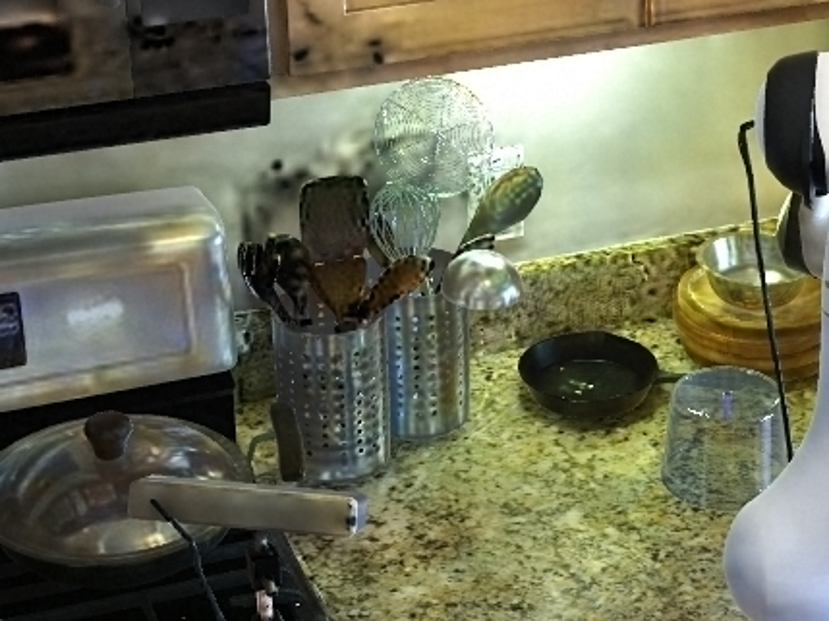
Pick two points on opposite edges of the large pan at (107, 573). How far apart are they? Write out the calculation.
Physical size ~ 15.1 cm
Edges: (21, 566), (181, 569)
Size in pixels = sqrt((181 - 21)**2 + (569 - 566)**2) = 160 px
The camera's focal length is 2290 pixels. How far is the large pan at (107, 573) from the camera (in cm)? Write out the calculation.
Distance = focal length * physical size / size in pixels = 2290 * 15.1 / 160 = 216.1 cm
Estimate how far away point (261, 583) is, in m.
1.721
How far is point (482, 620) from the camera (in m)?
2.204
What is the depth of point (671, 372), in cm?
257.0
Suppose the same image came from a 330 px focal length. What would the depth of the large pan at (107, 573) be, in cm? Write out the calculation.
Distance = focal length * physical size / size in pixels = 330 * 15.1 / 160 = 31.1 cm
